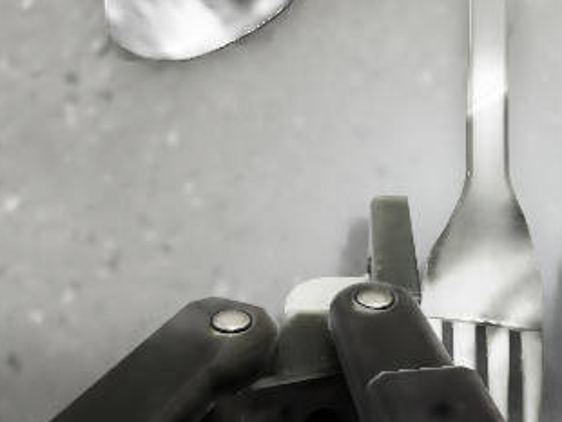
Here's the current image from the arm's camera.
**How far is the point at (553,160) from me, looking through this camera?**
182 mm.

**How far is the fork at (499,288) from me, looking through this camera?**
172 mm.

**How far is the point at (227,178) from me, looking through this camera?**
185 mm.

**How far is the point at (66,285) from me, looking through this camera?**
184 mm.

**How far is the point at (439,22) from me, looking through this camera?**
187 mm.

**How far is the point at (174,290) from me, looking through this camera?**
183 mm.

